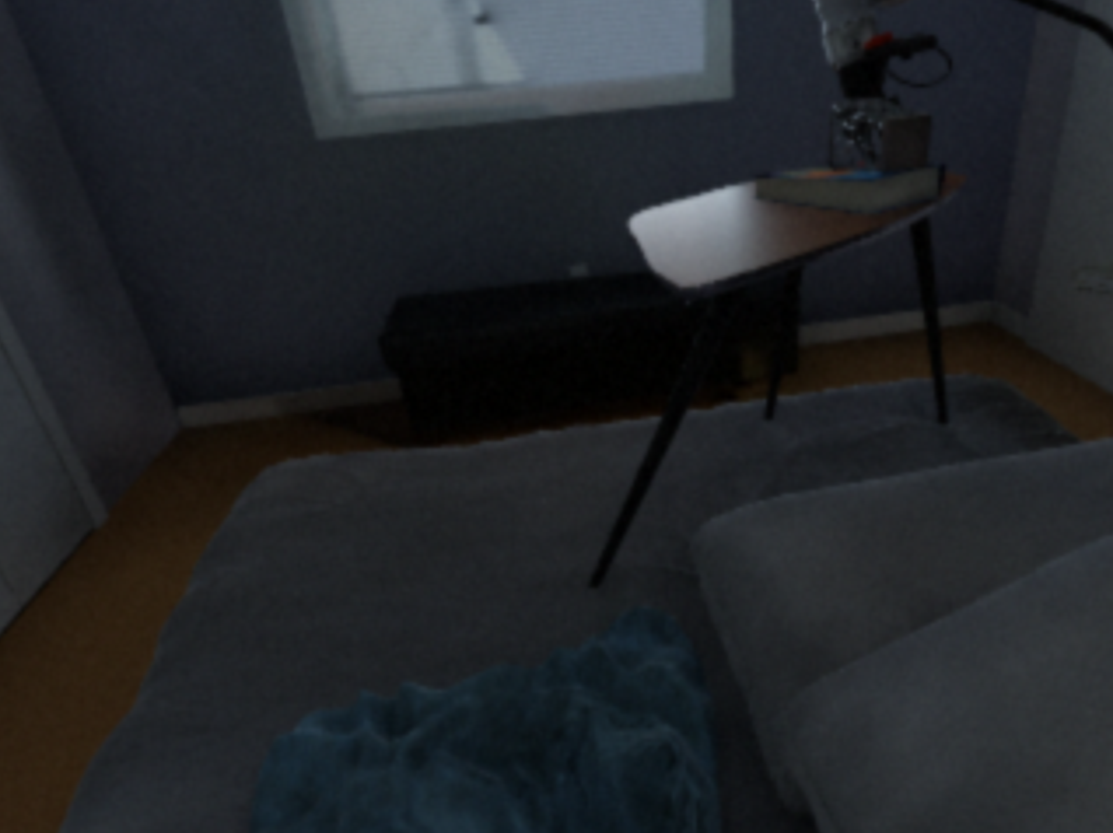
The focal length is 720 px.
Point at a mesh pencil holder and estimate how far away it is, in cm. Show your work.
Location: (897, 141)
Endpoints: (829, 136), (931, 136)
Size in the image = 931 - 829 = 102 px
Actual size ~ 14.5 cm
Depth = focal length * actual size / size in the image = 720 * 14.5 / 102 = 102.4 cm
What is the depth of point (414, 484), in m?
1.355
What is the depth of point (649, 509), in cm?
121.5
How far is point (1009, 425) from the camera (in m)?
1.438
